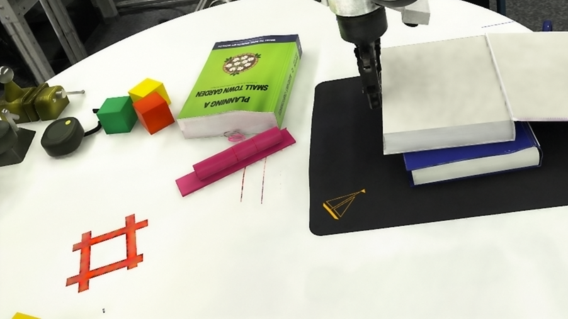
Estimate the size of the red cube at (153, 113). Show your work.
Physical span ≈ 6.9 cm
Edge pixels: (145, 96), (161, 128)
Span in pixels = √((161 − 145)² + (128 − 96)²) = 36 px
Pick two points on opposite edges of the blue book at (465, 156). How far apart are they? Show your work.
Physical span ≈ 18.3 cm
Edge pixels: (406, 170), (537, 141)
Span in pixels = √((537 − 406)² + (170 − 141)²) = 134 px
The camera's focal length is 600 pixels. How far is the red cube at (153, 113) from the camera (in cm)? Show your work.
Depth = focal length × physical span ÷ span in pixels = 600 × 6.9 ÷ 36 = 115.0 cm
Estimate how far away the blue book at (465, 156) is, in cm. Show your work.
Depth = focal length × physical span ÷ span in pixels = 600 × 18.3 ÷ 134 = 81.9 cm
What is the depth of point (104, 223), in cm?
93.5
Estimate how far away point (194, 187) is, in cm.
95.4
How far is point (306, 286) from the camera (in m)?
0.760
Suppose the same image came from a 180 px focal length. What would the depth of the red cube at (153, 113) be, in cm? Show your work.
Depth = focal length × physical span ÷ span in pixels = 180 × 6.9 ÷ 36 = 34.5 cm
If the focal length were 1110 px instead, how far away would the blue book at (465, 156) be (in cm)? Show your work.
Depth = focal length × physical span ÷ span in pixels = 1110 × 18.3 ÷ 134 = 151.6 cm
